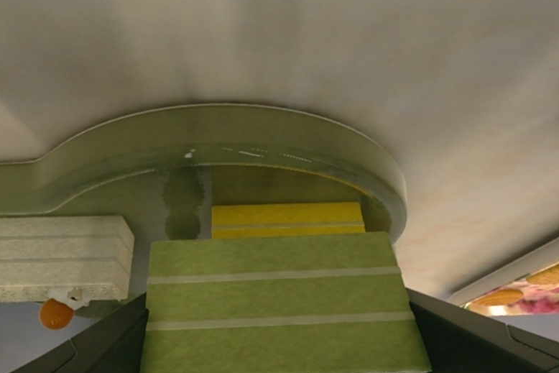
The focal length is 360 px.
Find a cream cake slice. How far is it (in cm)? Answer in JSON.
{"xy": [52, 254], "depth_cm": 15.4}
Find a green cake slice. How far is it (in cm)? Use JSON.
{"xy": [333, 301], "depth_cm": 8.7}
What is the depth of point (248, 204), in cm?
15.7
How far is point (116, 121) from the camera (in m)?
0.11
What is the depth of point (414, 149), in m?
0.13
